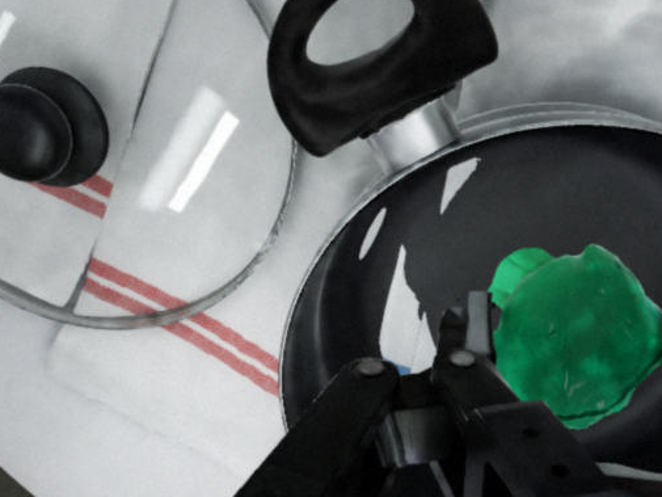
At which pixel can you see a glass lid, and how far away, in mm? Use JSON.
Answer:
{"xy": [118, 142], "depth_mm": 317}

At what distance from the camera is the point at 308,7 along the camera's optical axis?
197 mm

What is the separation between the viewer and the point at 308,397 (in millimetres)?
293

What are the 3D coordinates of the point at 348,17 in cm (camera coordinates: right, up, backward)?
(1.1, 11.5, -29.6)

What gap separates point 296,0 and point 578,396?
0.493 feet

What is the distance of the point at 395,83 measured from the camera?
0.201 m

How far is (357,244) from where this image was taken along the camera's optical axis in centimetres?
32.6

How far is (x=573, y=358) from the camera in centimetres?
13.6

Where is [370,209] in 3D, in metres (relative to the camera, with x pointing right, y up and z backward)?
(0.023, 0.021, -0.311)

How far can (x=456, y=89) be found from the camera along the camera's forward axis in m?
0.299

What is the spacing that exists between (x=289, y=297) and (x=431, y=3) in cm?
20.4

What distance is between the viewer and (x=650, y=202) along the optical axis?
293 millimetres

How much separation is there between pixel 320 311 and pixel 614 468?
233 mm

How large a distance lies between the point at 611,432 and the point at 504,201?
16.3 cm

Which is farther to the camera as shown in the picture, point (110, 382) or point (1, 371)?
point (1, 371)

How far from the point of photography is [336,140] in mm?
223

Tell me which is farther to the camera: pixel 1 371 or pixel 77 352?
pixel 1 371
